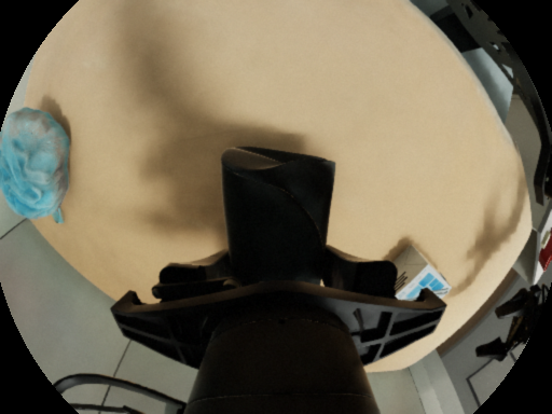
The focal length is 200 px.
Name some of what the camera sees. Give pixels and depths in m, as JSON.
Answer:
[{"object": "blue mesh bath puff", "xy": [56, 178], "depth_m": 0.125}, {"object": "black curved container", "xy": [270, 187], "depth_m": 0.096}]

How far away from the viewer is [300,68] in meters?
0.13

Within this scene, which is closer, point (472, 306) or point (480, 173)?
point (480, 173)

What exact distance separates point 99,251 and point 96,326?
0.470 feet

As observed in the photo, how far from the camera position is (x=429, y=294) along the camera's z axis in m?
0.07

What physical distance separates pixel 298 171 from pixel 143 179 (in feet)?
0.51

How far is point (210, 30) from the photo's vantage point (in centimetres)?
11.4

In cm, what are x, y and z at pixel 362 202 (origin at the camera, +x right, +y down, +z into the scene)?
(8.2, -0.5, 17.4)

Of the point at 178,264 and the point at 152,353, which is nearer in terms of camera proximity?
the point at 178,264

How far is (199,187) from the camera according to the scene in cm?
17.0

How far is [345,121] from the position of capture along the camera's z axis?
0.481 ft

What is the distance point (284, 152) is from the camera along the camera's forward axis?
4.75 inches

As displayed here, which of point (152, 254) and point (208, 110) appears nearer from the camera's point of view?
point (208, 110)

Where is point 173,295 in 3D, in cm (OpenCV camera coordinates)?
(-4.8, 4.2, 7.7)

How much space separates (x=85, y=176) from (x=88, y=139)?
0.05m

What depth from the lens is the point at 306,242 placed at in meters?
0.12

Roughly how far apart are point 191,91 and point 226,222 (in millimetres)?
121

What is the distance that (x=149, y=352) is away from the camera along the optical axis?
219 mm
